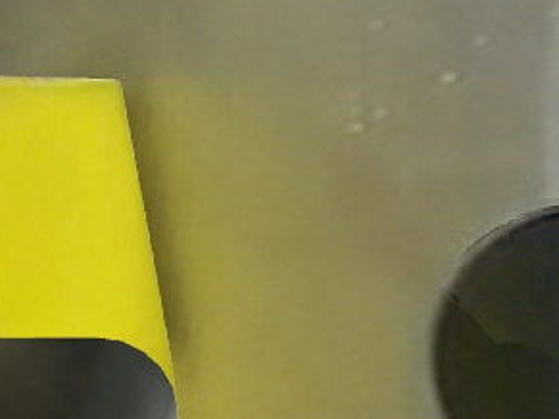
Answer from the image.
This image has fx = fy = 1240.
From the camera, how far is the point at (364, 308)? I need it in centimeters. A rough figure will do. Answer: 27 centimeters
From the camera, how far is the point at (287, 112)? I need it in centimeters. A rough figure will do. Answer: 27 centimeters
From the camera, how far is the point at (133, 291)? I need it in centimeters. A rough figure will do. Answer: 26 centimeters
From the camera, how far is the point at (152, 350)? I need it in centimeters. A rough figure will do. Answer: 27 centimeters
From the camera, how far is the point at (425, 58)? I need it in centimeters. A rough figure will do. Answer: 27 centimeters
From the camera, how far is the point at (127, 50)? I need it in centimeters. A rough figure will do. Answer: 28 centimeters
